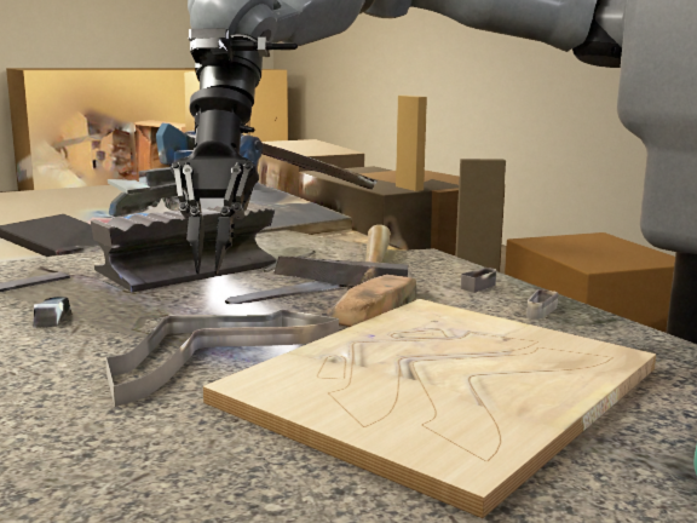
- I'd like to know the distance between the hammer at (329, 273) and the long dark lever at (340, 171). (Unit: cm) Tell me briefly.
- 101.6 cm
- What distance separates the small metal block at (58, 311) from the camera (cm)? Tell me briefly.
- Roughly 86.2 cm from the viewpoint.
- Along the viewing direction, how far away is the hammer at (329, 273) (cm)? Tell me briefly.
- 100.5 cm from the camera.
- Depth reading at the surface at (243, 397) (cm)? Tell me briefly.
- The camera is 64.3 cm from the surface at (243, 397).
- What's the z-distance of the surface at (35, 492) from the camera (cm)? Tell me briefly.
- About 53.0 cm from the camera.
- In terms of depth, which comes first from the camera: the long dark lever at (340, 171) or the light wooden board at (416, 369)? Tell me briefly.
- Should be the light wooden board.
- Give me the direct distance from the small metal block at (58, 311) to the light wooden board at (416, 369). (Unit: cm) Tell me briefly.
- approx 41.3 cm
